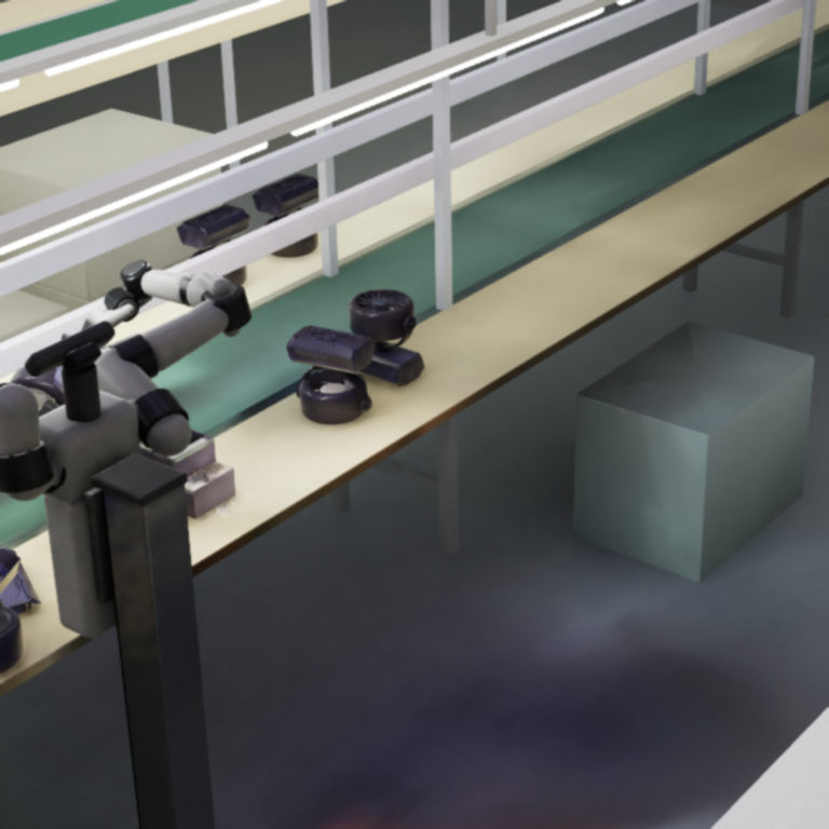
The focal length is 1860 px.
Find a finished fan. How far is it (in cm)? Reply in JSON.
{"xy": [386, 306], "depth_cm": 447.5}
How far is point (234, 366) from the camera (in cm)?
462.7
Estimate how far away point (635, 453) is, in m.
5.04
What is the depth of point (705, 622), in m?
4.91
